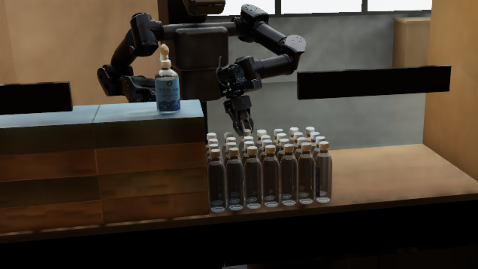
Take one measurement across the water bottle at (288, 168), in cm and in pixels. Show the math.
Real size: about 20.6 cm
Edges: (288, 144), (288, 205)
Size in the image = 205 - 144 = 61 px
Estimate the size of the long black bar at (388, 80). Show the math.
Real size: about 50.5 cm
Edges: (296, 86), (450, 77)
Size in the image = sqrt((450 - 296)^2 + (86 - 77)^2) = 154 px
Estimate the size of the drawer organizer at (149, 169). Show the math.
Real size: about 38.2 cm
Edges: (147, 102), (153, 219)
Size in the image = sqrt((153 - 147)^2 + (219 - 102)^2) = 117 px
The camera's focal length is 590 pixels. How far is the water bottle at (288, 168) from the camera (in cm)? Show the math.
Depth = focal length * real size / size in the image = 590 * 20.6 / 61 = 199.2 cm
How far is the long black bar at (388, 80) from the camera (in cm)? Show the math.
Depth = focal length * real size / size in the image = 590 * 50.5 / 154 = 193.5 cm
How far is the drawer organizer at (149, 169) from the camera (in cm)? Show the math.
Depth = focal length * real size / size in the image = 590 * 38.2 / 117 = 192.6 cm
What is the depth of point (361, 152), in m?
2.49
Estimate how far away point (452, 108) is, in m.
2.30
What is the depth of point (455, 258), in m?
2.14
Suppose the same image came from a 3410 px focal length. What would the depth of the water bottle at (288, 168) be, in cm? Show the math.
Depth = focal length * real size / size in the image = 3410 * 20.6 / 61 = 1151.6 cm
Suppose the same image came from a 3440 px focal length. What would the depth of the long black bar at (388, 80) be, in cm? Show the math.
Depth = focal length * real size / size in the image = 3440 * 50.5 / 154 = 1128.1 cm
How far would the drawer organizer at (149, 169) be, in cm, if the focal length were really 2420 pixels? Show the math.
Depth = focal length * real size / size in the image = 2420 * 38.2 / 117 = 790.1 cm
